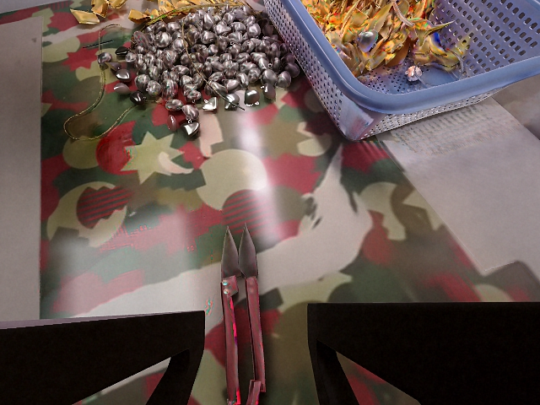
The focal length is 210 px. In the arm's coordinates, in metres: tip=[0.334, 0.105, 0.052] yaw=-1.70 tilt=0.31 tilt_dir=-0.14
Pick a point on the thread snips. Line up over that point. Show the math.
Thread snips: at (229, 256)
Where the gripper would land: (261, 309)
Gap right in the image: about -0.023 m
Gap up in the image: about 0.033 m
Image right, in the arm's axes = (cos(yaw), sin(yaw)) = (cos(-1.70), sin(-1.70)) = (-0.129, -0.992)
Image up, in the arm's axes = (-sin(yaw), cos(yaw)) = (0.992, -0.129)
Move = gap right * image right + gap up * image up = -0.023 * (-0.129, -0.992) + 0.033 * (0.992, -0.129) = (0.036, 0.019) m
Goal = tip + move = (0.334, 0.105) + (0.036, 0.019) = (0.370, 0.124) m
Distance to move = sqrt(0.036^2 + 0.019^2) = 0.041 m
Already lined up (within 0.02 m)? 0.041 >= 0.02, so no
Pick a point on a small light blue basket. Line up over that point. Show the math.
Small light blue basket: at (407, 106)
Where the gripper would land: (261, 309)
Gap right in the image: about 0.085 m
Gap up in the image: about 0.110 m
Image right, in the arm's axes = (cos(yaw), sin(yaw)) = (cos(-1.70), sin(-1.70)) = (-0.129, -0.992)
Image up, in the arm's axes = (-sin(yaw), cos(yaw)) = (0.992, -0.129)
Move = gap right * image right + gap up * image up = 0.085 * (-0.129, -0.992) + 0.110 * (0.992, -0.129) = (0.098, -0.099) m
Goal = tip + move = (0.334, 0.105) + (0.098, -0.099) = (0.432, 0.006) m
Distance to move = sqrt(0.098^2 + (-0.099)^2) = 0.139 m
Already lined up (within 0.02 m)? 0.139 >= 0.02, so no
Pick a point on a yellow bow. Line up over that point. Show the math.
Yellow bow: at (88, 18)
Where the gripper would land: (261, 309)
Gap right in the image: about -0.207 m
Gap up in the image: about 0.306 m
Image right, in the arm's axes = (cos(yaw), sin(yaw)) = (cos(-1.70), sin(-1.70)) = (-0.129, -0.992)
Image up, in the arm's axes = (-sin(yaw), cos(yaw)) = (0.992, -0.129)
Move = gap right * image right + gap up * image up = -0.207 * (-0.129, -0.992) + 0.306 * (0.992, -0.129) = (0.330, 0.166) m
Goal = tip + move = (0.334, 0.105) + (0.330, 0.166) = (0.664, 0.271) m
Distance to move = sqrt(0.330^2 + 0.166^2) = 0.369 m
Already lined up (within 0.02 m)? 0.369 >= 0.02, so no
